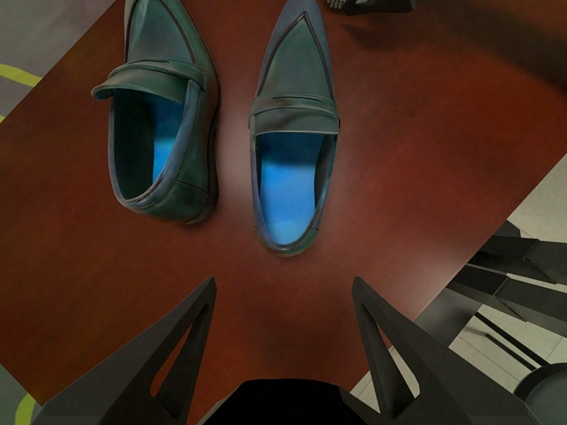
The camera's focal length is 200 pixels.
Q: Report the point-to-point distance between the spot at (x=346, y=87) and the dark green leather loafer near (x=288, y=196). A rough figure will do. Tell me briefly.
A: Straight line: 17 cm.
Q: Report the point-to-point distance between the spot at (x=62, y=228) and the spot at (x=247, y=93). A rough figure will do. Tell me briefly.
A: Straight line: 31 cm.
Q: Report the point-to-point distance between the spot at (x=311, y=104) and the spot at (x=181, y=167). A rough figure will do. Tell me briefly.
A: Straight line: 13 cm.
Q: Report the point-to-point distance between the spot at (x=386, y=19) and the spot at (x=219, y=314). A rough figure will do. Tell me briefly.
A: Straight line: 46 cm.
